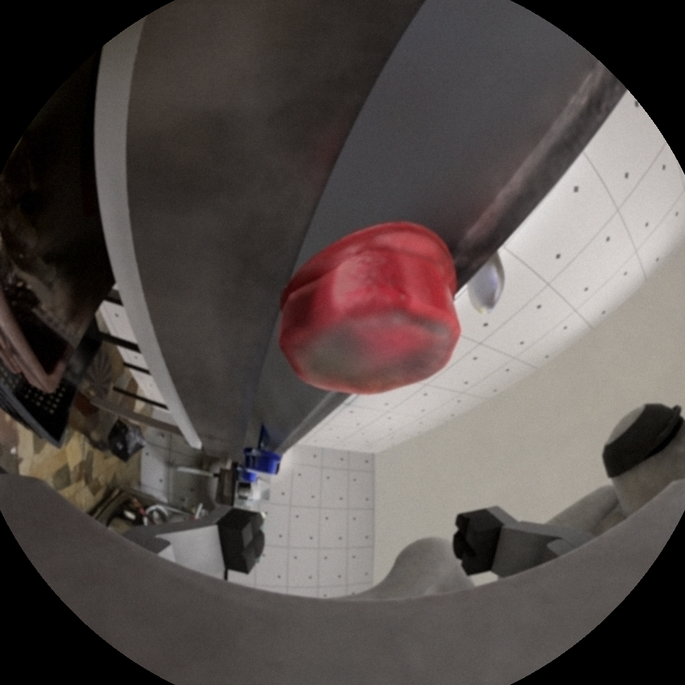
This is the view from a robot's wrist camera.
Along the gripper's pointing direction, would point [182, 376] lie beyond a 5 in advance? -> yes
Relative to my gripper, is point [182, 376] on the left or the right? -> left
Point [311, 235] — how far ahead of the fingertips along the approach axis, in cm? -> approximately 1.6 cm
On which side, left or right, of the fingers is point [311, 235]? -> left
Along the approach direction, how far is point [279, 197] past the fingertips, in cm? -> approximately 0.6 cm
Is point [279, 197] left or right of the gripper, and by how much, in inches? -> left by 1.4 in
